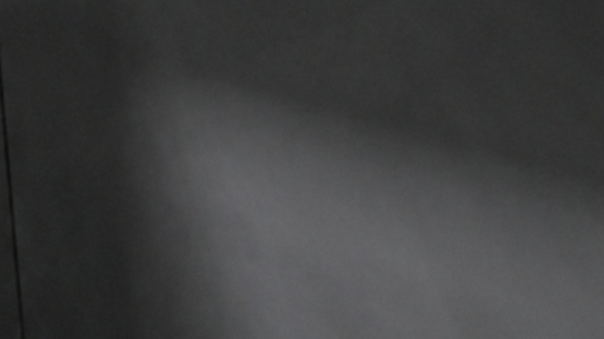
Is the spot at (591, 221) more than 200 centimetres from where the picture was taken?
no

What is the true 3D distance from the spot at (287, 24) to the spot at (589, 308)?
24 centimetres

How far into the scene is the spot at (125, 28), counting from the camera?
90 centimetres

How far off is the spot at (396, 79) from whoever took this picture?
81 centimetres

camera to the spot at (395, 306) longer than camera to the spot at (572, 118)?
yes

Where along the depth axis is the spot at (287, 24), counting from the camera?
83 centimetres

